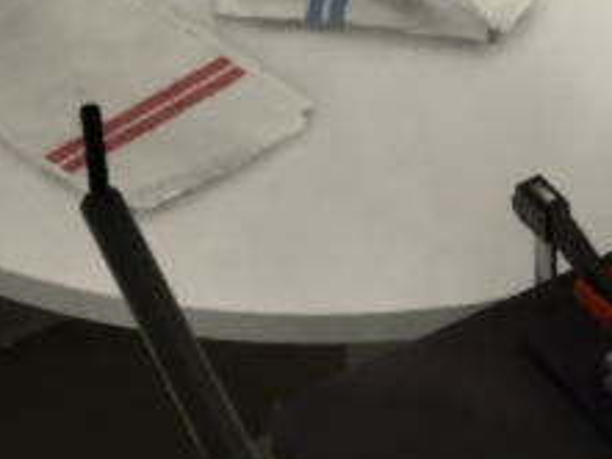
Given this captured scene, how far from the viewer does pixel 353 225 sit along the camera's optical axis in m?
3.328

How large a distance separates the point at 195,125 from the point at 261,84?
5.5 centimetres

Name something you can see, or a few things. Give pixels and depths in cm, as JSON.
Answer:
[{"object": "white towel", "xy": [181, 81], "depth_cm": 343.2}]

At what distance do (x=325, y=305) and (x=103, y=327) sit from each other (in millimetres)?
1119

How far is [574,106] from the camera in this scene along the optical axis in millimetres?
3398

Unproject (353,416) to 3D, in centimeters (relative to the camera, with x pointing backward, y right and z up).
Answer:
(-310.8, 2.6, -10.4)

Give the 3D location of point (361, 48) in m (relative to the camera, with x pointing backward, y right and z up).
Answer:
(-3.453, 0.034, 0.113)

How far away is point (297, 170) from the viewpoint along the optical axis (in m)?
3.370

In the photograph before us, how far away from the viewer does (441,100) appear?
3410 millimetres

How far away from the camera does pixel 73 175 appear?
3369 millimetres

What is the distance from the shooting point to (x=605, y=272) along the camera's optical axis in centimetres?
313.6

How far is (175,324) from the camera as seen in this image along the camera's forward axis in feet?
8.570

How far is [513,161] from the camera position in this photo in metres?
3.362
